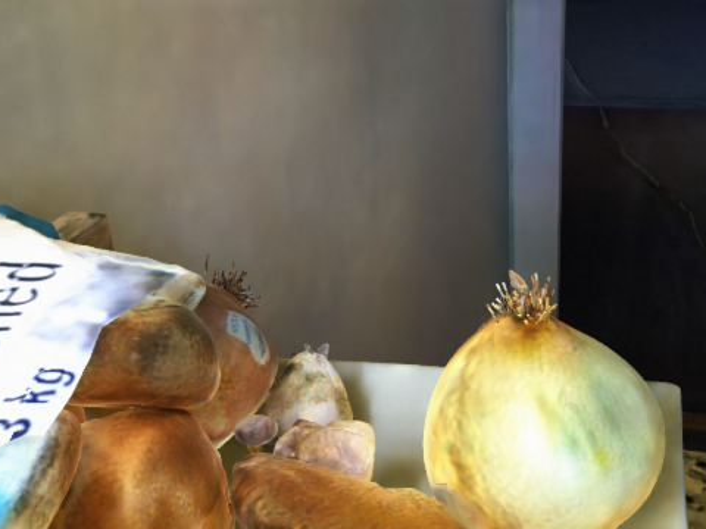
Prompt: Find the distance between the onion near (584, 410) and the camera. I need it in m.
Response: Seen from the camera, the onion near (584, 410) lies at a depth of 0.312 metres.

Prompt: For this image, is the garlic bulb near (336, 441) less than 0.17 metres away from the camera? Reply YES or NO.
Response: NO.

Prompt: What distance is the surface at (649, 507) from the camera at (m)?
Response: The camera is separated from the surface at (649, 507) by 0.360 metres.

